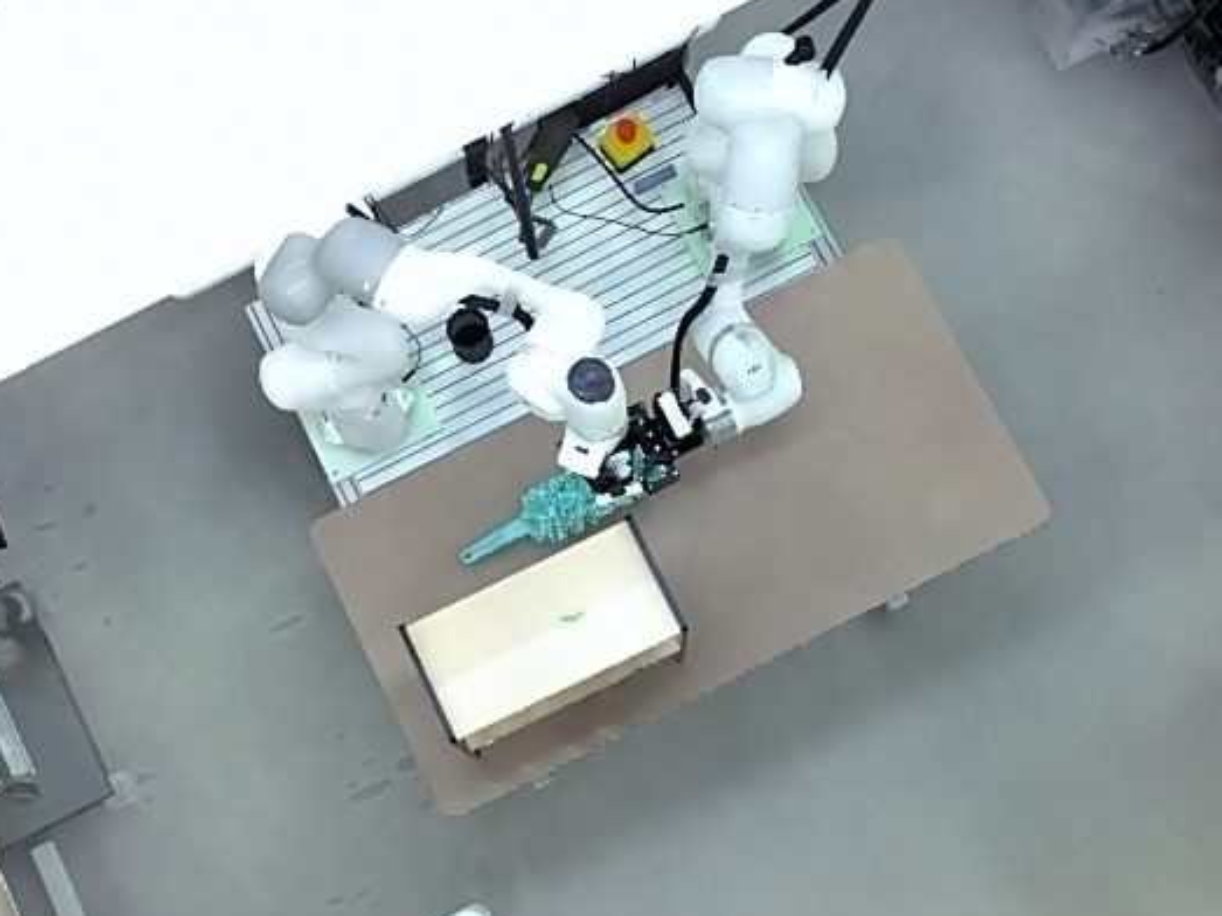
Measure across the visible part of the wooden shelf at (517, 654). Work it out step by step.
Physical size: about 40.9 cm
Edges: (430, 697), (665, 583)
Size in pixels = sqrt((665 - 430)^2 + (697 - 583)^2) = 261 px
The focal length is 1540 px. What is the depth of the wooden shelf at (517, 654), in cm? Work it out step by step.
Depth = focal length * physical size / size in pixels = 1540 * 40.9 / 261 = 241.3 cm
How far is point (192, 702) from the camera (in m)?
3.668
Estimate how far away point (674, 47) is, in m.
2.972
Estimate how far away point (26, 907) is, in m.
3.627
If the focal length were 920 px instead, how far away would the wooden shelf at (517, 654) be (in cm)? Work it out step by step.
Depth = focal length * physical size / size in pixels = 920 * 40.9 / 261 = 144.2 cm
